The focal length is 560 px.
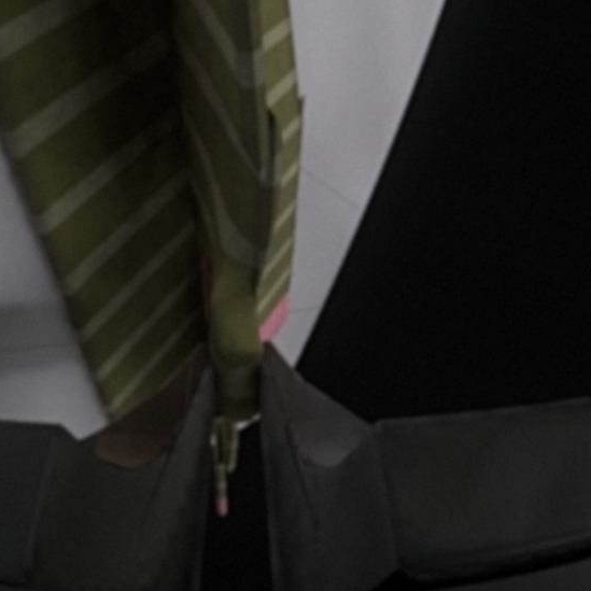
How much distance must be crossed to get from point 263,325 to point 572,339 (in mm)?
994

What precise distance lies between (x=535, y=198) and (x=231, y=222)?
1154 mm

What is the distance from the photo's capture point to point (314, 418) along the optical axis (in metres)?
0.089

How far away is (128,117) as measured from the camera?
0.142m

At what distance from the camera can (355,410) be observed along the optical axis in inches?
50.00

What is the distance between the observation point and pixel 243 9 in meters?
0.073

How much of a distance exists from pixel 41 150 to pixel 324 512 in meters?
0.105

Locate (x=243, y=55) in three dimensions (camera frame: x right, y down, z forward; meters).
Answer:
(-0.007, -0.037, 0.080)

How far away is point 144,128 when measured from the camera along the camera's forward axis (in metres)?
0.151

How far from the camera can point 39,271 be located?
0.144 m

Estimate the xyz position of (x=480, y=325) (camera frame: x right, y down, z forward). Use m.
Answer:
(0.406, 0.070, 1.191)

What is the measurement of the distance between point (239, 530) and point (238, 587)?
163mm

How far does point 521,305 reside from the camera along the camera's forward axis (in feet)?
3.740

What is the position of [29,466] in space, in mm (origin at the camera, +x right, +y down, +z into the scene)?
(-16, 11, 32)

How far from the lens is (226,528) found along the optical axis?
1377 millimetres

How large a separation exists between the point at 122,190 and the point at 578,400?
0.143m

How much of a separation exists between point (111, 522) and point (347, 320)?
4.142ft

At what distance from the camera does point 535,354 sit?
114.9 centimetres
